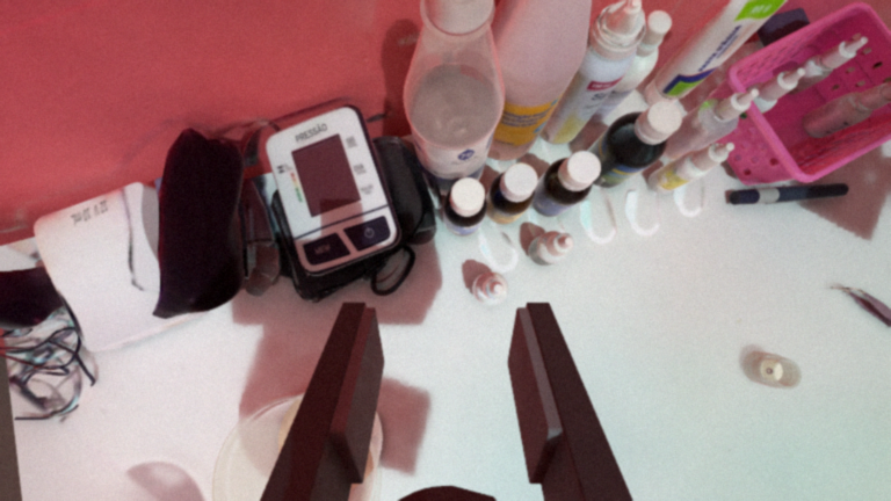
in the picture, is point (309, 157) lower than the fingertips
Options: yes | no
no
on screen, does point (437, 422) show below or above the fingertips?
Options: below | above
below
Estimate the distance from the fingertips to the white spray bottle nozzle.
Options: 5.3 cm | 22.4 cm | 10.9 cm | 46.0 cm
22.4 cm
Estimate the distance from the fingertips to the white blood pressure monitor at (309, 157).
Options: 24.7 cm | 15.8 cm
24.7 cm
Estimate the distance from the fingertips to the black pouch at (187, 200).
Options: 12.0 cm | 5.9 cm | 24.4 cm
24.4 cm
